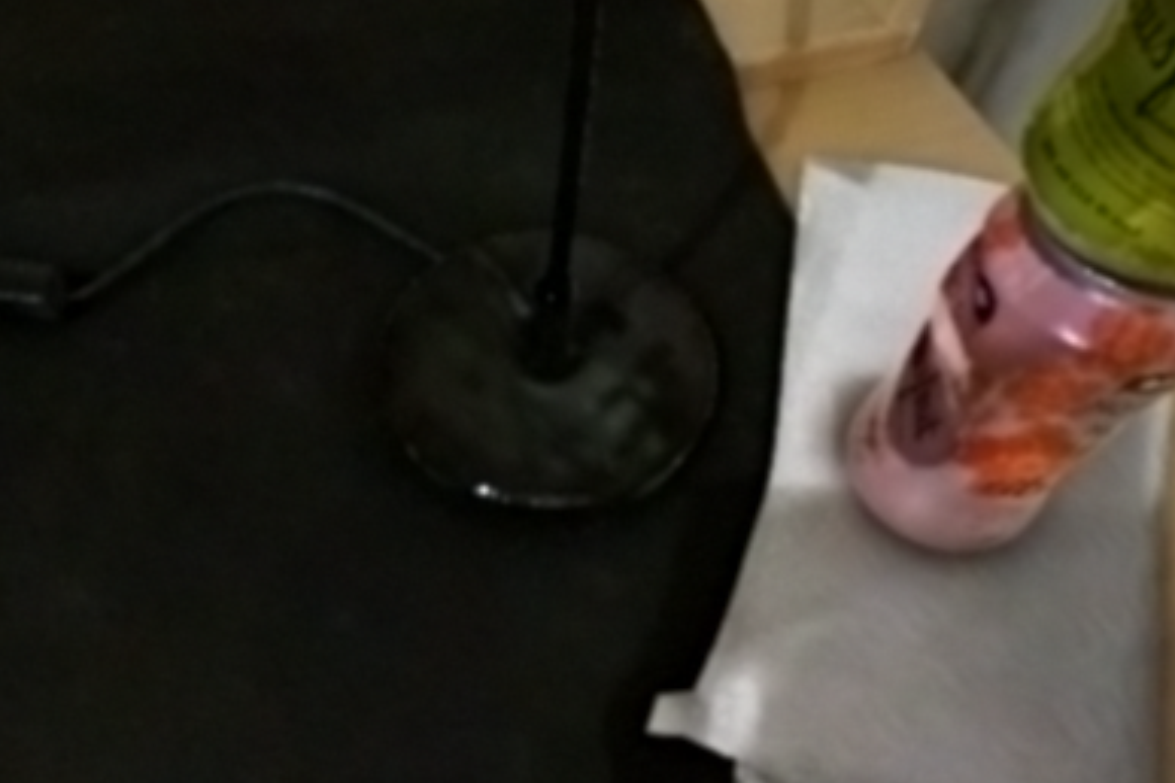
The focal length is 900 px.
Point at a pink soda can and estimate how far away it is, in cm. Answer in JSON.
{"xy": [1021, 326], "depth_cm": 22.2}
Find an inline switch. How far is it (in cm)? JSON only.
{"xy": [10, 280], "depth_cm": 33.5}
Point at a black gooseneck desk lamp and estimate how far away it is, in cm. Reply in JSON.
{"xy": [578, 344], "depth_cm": 32.5}
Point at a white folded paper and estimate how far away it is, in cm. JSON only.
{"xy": [848, 757], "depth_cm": 26.2}
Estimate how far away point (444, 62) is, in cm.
40.0
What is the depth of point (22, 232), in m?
0.362
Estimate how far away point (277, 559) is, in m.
0.305
